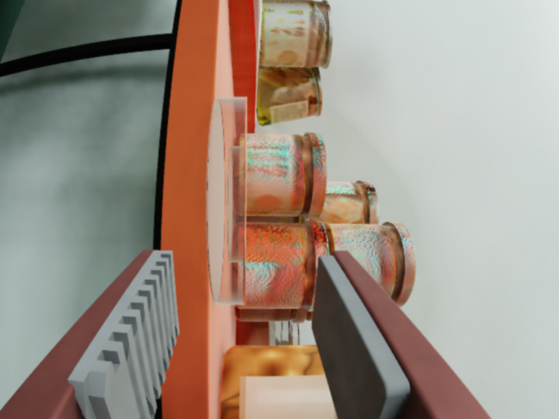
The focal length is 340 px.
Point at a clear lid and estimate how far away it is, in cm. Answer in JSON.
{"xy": [233, 134], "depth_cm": 10.4}
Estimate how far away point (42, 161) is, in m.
0.72
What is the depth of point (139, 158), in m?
0.71
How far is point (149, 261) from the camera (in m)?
0.06
